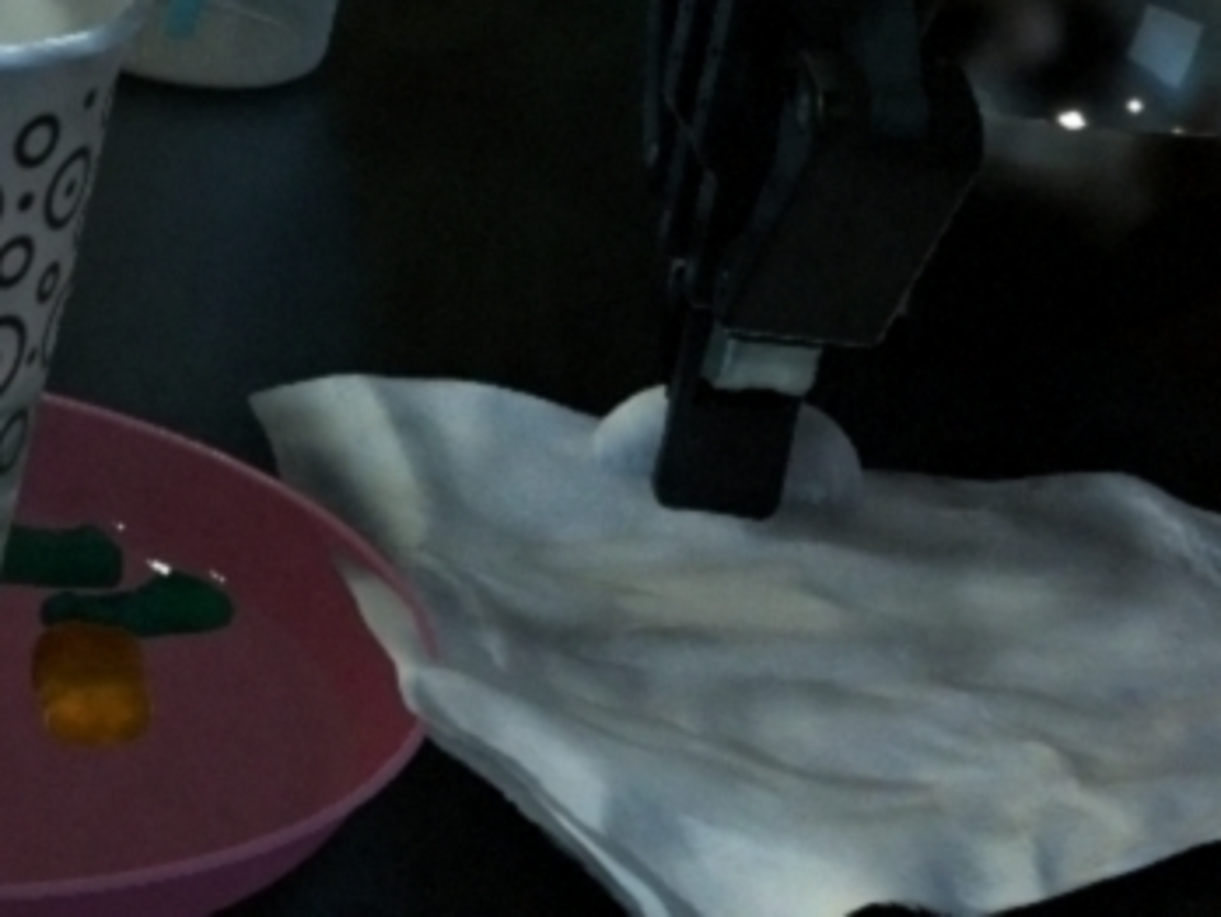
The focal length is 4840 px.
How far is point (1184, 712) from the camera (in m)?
0.781
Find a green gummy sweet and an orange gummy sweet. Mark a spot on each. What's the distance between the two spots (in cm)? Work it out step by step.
Green gummy sweet: pixel (152, 607), depth ≈ 76.5 cm
Orange gummy sweet: pixel (96, 677), depth ≈ 73.5 cm
Gap in the image plane ≈ 1.1 cm
Depth gap = 76.5 - 73.5 = 3.0 cm
Distance = √(gap in the image plane² + depth gap²) = √(1.1² + 3.0²) = 3.2 cm
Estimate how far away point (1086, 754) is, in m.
0.752
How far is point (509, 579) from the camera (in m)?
0.778
